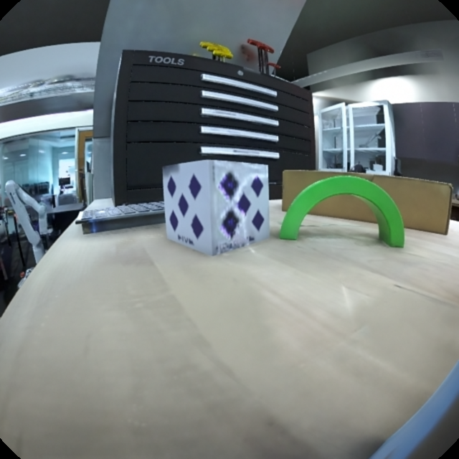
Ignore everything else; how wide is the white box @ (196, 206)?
108 millimeters
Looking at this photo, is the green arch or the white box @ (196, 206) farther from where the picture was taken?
the green arch
